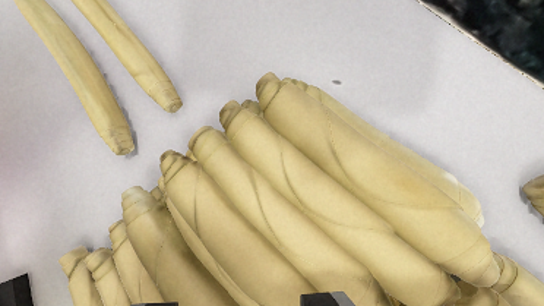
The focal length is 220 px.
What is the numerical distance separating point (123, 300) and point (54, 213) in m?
0.145

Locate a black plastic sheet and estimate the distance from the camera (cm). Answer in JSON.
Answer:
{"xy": [527, 5], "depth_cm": 18.3}

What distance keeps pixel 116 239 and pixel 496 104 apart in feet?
1.142

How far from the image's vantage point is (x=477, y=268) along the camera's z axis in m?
0.142

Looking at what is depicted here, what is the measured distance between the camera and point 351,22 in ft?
0.669

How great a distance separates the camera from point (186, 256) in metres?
0.177

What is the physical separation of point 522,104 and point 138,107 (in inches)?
13.51

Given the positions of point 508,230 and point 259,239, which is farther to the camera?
point 508,230

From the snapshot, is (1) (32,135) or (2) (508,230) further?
(1) (32,135)

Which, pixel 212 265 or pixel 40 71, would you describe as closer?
pixel 212 265

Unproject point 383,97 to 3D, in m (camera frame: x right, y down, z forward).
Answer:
(0.094, -0.049, 0.199)

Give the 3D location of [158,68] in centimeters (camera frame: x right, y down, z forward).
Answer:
(-11.9, -8.9, 21.6)

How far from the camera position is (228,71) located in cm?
22.1

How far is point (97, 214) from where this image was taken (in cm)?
24.0

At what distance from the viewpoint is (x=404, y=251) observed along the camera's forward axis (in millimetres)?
147

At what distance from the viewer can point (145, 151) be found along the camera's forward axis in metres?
0.233

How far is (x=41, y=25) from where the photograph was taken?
226 mm

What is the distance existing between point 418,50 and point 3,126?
495 millimetres

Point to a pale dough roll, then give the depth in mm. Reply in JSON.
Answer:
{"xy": [408, 217], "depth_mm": 142}
